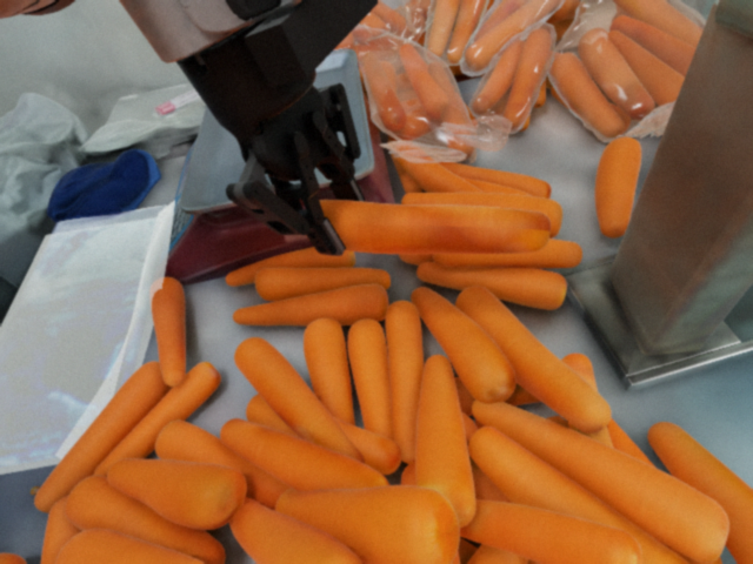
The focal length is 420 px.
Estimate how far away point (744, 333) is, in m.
0.417
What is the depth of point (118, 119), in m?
0.909
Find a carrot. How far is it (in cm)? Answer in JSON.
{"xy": [551, 384], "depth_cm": 33.2}
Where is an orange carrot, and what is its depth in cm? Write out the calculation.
Location: (447, 237)
Edges: (433, 253), (435, 204)
Span in pixels = sqrt((435 - 433)**2 + (253 - 204)**2) = 49 px
True span ~ 3.8 cm
Distance from the camera = focal length * true span / span in pixels = 420 * 3.8 / 49 = 32.6 cm
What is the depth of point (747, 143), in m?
0.242
